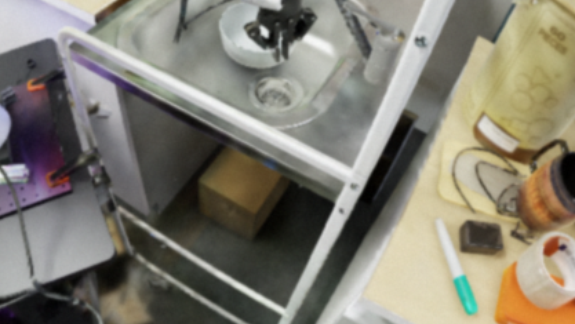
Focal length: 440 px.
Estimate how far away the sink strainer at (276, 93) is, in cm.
93.9
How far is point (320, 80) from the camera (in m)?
0.935
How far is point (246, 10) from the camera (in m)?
0.972
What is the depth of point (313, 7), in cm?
95.6
